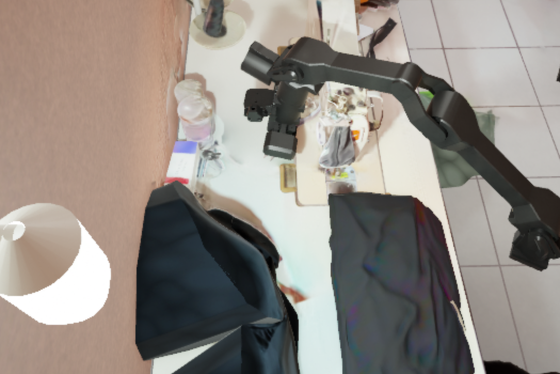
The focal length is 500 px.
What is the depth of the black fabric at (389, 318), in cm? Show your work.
Real size ≈ 21.4 cm
Endpoints: (338, 325), (459, 309)
Size in pixels = √((459 − 338)² + (325 − 309)²) = 122 px
Depth = focal length × real size ÷ size in pixels = 500 × 21.4 ÷ 122 = 87.7 cm
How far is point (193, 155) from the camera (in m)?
1.004
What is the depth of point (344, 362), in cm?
82.2
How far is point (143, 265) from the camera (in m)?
0.786
